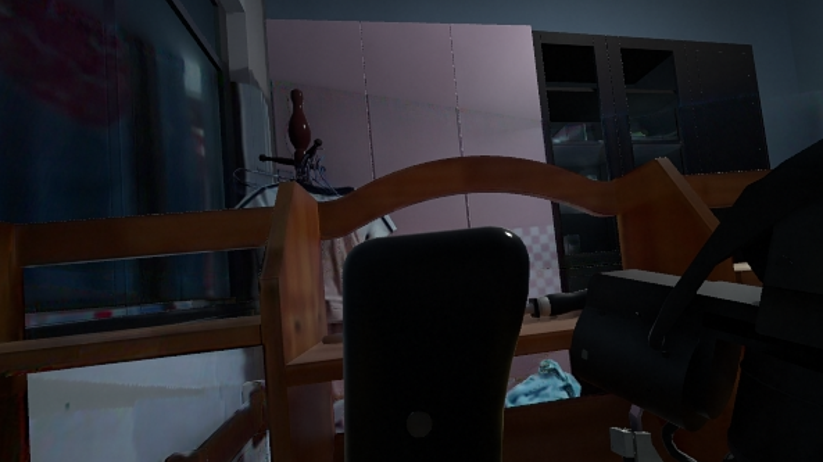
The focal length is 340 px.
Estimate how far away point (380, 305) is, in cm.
5.5
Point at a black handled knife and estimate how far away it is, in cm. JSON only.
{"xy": [446, 422], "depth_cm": 5.4}
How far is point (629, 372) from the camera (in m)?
0.169
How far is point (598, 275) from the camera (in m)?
0.191
